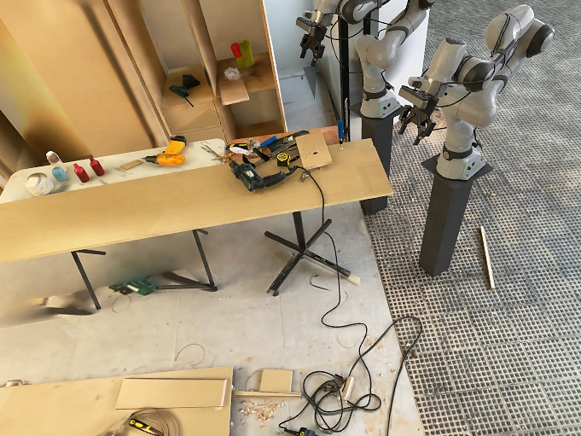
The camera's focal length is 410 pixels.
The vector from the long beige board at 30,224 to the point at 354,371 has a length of 6 ft.
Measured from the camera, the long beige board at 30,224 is 7 ft away.
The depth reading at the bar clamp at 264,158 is 7 ft.
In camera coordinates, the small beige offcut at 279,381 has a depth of 7 ft.
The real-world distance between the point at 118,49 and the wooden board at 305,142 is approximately 4 ft.
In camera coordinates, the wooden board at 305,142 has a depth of 7 ft.
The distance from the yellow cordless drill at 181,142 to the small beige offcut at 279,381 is 5 ft.
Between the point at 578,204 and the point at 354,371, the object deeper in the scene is the point at 578,204.
